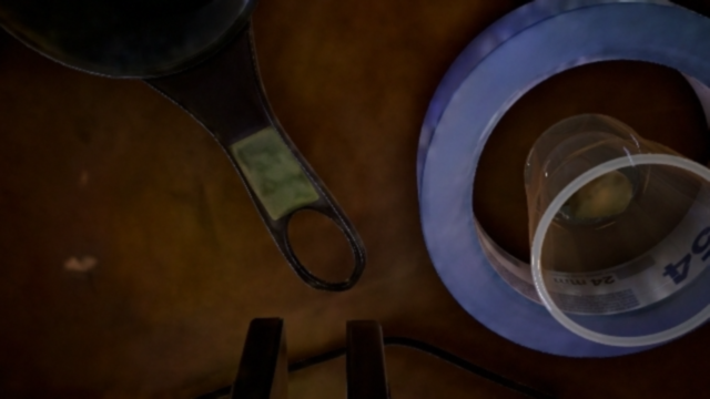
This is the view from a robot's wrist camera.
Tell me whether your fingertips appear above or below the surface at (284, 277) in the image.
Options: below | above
below

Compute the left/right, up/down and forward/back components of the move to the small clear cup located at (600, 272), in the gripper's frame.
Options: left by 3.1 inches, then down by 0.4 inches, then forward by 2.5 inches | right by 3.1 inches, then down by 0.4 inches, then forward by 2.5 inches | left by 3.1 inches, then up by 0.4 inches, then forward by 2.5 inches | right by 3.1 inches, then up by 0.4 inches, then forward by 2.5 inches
right by 3.1 inches, then down by 0.4 inches, then forward by 2.5 inches

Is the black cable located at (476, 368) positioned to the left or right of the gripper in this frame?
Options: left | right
right

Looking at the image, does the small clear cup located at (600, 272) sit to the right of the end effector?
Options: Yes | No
Yes

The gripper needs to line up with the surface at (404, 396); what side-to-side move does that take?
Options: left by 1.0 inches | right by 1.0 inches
right by 1.0 inches

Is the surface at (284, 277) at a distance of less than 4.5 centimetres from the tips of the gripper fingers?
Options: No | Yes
No

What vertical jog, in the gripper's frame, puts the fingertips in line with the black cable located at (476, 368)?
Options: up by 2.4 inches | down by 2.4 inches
down by 2.4 inches

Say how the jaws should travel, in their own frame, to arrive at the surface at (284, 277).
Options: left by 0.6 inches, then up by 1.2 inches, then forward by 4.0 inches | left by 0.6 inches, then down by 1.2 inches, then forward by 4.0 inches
left by 0.6 inches, then down by 1.2 inches, then forward by 4.0 inches

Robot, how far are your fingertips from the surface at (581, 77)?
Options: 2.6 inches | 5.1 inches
5.1 inches

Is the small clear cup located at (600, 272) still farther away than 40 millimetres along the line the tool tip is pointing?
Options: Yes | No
Yes

